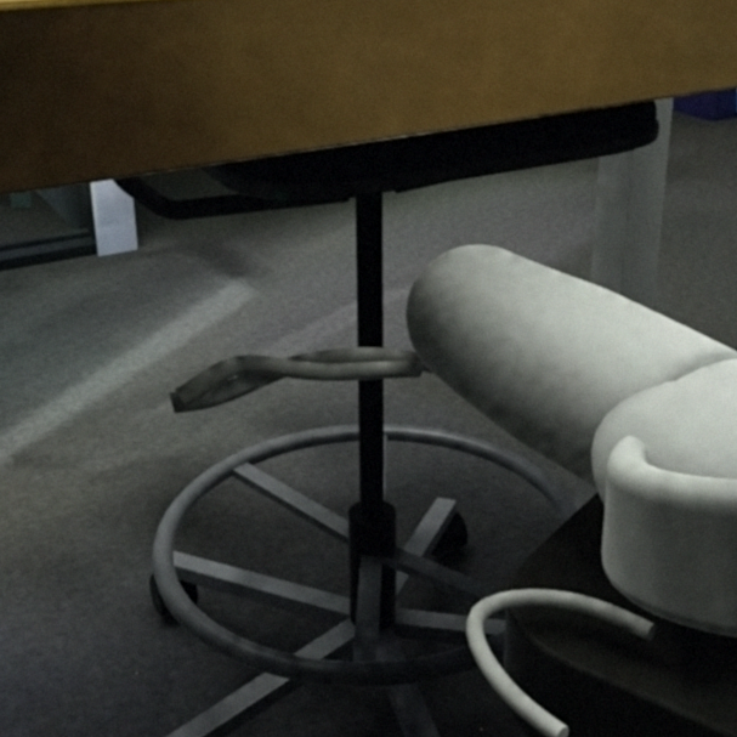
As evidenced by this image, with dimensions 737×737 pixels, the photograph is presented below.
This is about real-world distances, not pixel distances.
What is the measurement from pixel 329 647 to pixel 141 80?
1213 millimetres

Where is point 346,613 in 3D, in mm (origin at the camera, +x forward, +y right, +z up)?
(1404, -25, -292)

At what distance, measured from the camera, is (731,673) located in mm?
195

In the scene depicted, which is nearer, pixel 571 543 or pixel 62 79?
pixel 62 79

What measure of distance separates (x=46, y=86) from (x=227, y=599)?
4.956ft

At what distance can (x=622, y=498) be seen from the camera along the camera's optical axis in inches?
6.35

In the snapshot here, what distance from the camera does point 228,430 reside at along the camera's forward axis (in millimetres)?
2088

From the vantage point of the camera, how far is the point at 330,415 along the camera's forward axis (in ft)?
6.985

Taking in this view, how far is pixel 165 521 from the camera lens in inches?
53.45

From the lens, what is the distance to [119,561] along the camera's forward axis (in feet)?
5.716

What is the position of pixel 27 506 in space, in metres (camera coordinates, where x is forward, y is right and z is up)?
(1.880, -0.540, -0.217)

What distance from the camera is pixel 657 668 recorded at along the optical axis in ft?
0.645

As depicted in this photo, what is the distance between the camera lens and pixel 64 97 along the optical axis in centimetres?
20.0

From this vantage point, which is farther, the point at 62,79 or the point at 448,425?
the point at 448,425

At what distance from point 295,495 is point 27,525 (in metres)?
0.601

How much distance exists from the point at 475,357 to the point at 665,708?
0.074 meters

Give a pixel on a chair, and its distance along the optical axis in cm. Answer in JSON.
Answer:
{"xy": [372, 534], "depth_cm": 131.5}

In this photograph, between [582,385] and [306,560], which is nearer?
[582,385]
